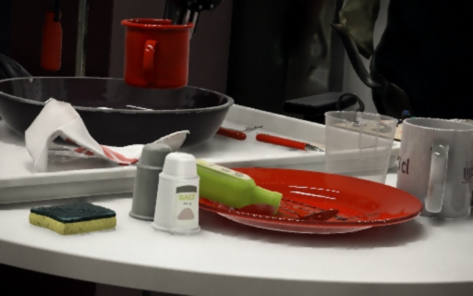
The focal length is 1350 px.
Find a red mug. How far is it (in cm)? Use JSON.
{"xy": [146, 43], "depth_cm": 165.2}
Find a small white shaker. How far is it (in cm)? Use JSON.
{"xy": [170, 202], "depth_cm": 126.0}
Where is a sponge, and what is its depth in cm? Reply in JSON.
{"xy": [74, 222], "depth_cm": 122.6}
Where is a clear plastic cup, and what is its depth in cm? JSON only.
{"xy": [355, 140], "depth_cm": 148.1}
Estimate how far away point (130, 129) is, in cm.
159.8
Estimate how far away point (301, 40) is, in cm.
295.5
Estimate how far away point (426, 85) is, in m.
2.783
